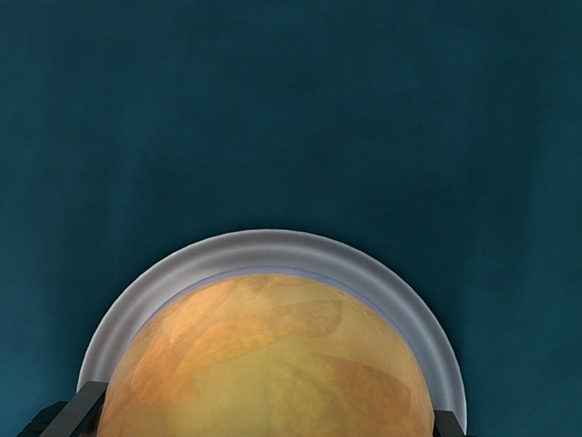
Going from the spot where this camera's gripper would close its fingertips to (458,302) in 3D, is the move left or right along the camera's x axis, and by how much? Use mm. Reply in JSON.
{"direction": "right", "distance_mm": 44}

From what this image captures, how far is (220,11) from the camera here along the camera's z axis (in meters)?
0.149

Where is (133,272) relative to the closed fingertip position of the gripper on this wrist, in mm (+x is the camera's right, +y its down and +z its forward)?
(-30, -36, 6)

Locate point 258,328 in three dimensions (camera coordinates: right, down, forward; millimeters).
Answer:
(-6, 20, 122)

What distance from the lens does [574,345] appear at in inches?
6.17

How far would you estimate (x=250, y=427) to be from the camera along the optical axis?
0.108 metres

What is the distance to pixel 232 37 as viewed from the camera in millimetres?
150

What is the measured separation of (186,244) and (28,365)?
1.85 inches

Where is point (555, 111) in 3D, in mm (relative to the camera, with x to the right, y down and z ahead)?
(58, -23, 150)

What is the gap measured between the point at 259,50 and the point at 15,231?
6.9 cm

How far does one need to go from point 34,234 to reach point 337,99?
0.075m

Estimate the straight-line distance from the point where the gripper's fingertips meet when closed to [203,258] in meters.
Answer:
0.042

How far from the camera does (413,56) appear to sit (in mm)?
149

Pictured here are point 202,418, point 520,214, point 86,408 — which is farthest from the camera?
point 520,214

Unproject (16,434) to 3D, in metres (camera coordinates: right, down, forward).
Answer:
(-0.065, 0.051, 0.162)

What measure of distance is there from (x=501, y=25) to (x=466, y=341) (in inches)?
2.77

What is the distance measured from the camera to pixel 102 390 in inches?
5.61

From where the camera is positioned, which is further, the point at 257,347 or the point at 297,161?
the point at 297,161

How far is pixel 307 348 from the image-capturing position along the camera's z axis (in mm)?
120

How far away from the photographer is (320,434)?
0.109m

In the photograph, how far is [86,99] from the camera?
0.152 m

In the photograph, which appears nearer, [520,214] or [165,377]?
[165,377]

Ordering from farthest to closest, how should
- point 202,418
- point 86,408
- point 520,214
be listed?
point 520,214, point 86,408, point 202,418

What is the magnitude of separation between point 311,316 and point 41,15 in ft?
0.289

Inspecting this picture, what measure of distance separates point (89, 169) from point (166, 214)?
2.0 cm

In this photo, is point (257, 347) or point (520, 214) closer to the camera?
point (257, 347)
